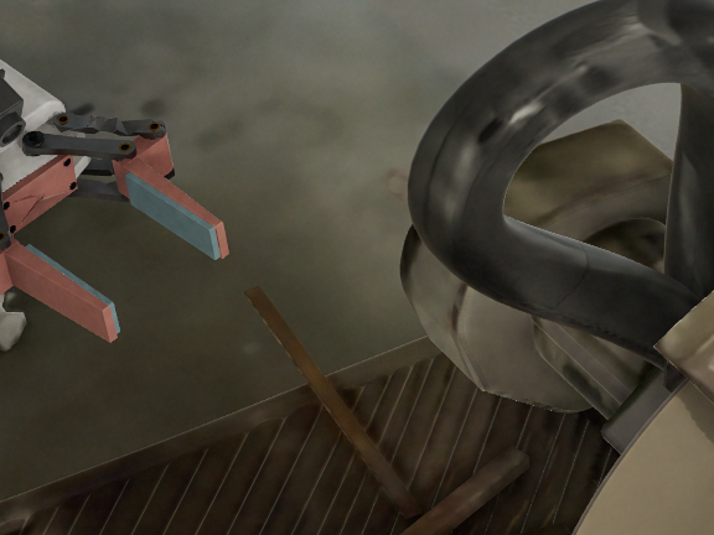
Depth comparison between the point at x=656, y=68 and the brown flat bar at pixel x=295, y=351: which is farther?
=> I'd go with the brown flat bar at pixel x=295, y=351.
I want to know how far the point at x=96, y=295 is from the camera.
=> Roughly 1276 mm.
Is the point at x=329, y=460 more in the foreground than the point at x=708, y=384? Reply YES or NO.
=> NO
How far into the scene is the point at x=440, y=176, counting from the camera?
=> Looks like 1162 mm.
